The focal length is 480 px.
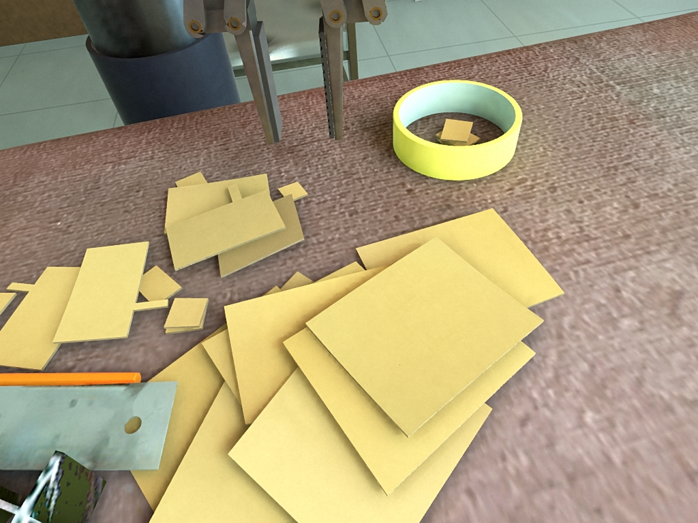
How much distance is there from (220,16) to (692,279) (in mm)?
272

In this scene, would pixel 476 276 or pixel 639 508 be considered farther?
pixel 476 276

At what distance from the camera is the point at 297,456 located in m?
0.189

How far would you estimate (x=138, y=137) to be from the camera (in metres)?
0.367

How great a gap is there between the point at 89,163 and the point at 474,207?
275mm

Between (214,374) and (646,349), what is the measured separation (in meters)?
0.202

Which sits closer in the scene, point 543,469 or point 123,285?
point 543,469

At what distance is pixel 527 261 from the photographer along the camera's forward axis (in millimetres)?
257

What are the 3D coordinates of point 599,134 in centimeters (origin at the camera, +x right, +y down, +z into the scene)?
(17.3, -8.8, 33.0)

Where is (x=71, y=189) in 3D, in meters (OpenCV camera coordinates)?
(-0.192, -0.050, 0.331)

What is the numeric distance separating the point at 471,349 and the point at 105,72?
620 millimetres

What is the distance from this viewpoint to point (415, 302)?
0.754 feet

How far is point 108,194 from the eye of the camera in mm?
324

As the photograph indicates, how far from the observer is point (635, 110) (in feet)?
1.133

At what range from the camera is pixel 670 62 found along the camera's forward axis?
38.5cm

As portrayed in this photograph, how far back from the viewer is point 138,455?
198 millimetres

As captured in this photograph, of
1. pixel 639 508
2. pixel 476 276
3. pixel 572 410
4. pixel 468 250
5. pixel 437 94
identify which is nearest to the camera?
pixel 639 508

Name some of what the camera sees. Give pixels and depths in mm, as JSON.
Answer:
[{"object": "yellow cardboard rectangle", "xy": [261, 212], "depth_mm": 289}, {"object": "yellow tape roll", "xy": [416, 104], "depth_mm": 346}]
